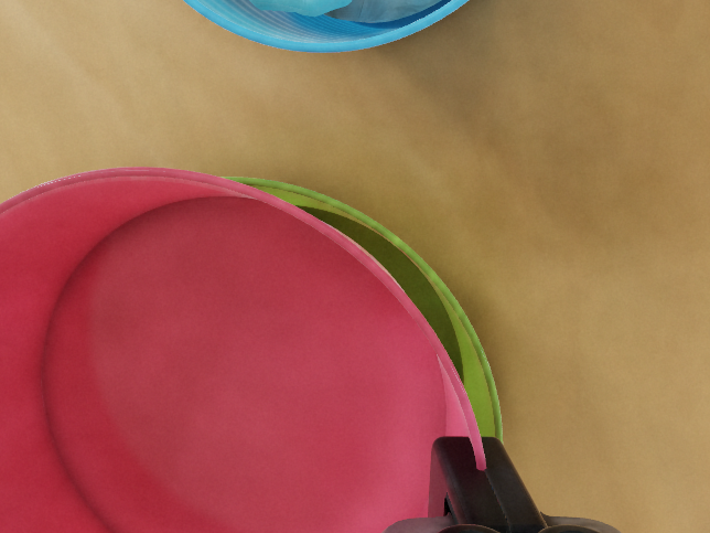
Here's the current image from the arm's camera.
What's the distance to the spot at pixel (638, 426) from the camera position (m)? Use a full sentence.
The spot at pixel (638, 426) sits 0.231 meters from the camera.
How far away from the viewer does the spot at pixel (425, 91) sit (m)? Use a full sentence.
The camera's distance to the spot at pixel (425, 91) comes out to 0.226 meters.
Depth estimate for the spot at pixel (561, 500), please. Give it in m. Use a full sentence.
Seen from the camera, the spot at pixel (561, 500) lies at a depth of 0.238 meters.
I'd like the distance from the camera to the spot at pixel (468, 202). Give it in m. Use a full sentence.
The picture puts the spot at pixel (468, 202) at a depth of 0.228 meters.
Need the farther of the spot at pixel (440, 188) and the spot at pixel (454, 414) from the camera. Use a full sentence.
Of the spot at pixel (440, 188) and the spot at pixel (454, 414), the one with the larger depth is the spot at pixel (440, 188).
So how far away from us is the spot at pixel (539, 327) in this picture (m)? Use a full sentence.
Along the camera's viewing axis, the spot at pixel (539, 327) is 0.231 meters out.
